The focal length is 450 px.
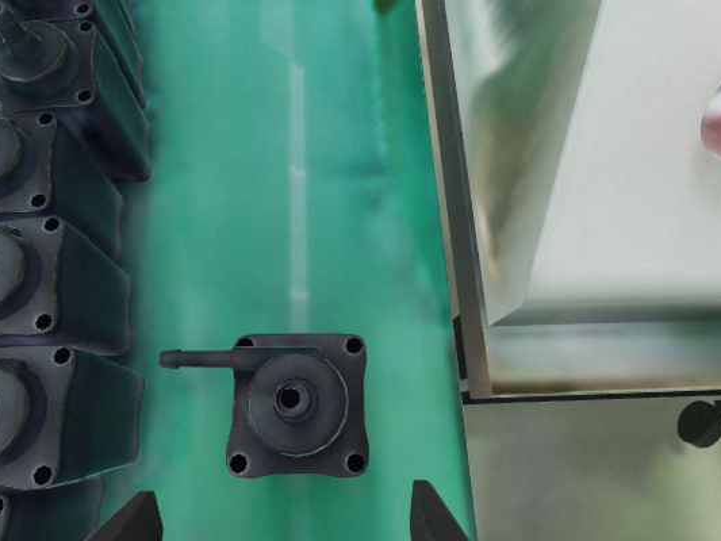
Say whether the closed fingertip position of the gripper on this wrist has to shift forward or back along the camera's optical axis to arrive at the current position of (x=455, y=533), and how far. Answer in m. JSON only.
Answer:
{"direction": "back", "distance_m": 0.021}

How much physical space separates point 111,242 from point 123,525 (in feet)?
0.50

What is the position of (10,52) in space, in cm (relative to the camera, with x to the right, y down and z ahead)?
(-12.8, -8.0, 16.0)

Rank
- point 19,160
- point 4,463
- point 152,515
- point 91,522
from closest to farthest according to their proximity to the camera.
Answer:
point 152,515 → point 4,463 → point 19,160 → point 91,522

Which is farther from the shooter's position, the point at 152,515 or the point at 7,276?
the point at 7,276

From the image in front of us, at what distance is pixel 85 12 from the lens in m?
0.18

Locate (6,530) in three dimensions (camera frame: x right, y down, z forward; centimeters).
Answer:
(-10.0, 7.3, 12.3)

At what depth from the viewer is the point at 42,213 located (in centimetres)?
15.5

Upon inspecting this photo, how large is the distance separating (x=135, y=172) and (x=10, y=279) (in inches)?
3.76

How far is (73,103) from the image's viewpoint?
0.550 feet

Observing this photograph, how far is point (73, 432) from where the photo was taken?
0.14 metres

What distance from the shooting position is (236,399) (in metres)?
0.14

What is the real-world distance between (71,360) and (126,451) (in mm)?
57

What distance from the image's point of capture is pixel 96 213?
0.632 feet

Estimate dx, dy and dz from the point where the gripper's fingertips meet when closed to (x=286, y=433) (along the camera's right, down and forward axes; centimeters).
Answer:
(-0.5, -0.5, 2.9)

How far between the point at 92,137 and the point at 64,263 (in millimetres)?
65

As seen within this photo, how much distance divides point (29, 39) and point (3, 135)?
0.123 feet

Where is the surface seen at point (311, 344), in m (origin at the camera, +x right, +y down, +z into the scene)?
(-0.016, 0.023, 0.144)

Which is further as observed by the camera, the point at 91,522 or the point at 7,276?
the point at 91,522

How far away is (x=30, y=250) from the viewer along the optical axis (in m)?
0.14

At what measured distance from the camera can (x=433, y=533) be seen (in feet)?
0.25

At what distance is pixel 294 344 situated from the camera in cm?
14.3

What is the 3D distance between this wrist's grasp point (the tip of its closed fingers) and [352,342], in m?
0.06

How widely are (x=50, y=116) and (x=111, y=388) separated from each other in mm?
104

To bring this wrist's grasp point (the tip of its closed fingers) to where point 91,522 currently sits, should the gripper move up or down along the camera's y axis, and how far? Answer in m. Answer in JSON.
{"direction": "down", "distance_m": 0.048}

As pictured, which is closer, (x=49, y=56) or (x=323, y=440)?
(x=323, y=440)

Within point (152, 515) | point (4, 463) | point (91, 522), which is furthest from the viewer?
point (91, 522)
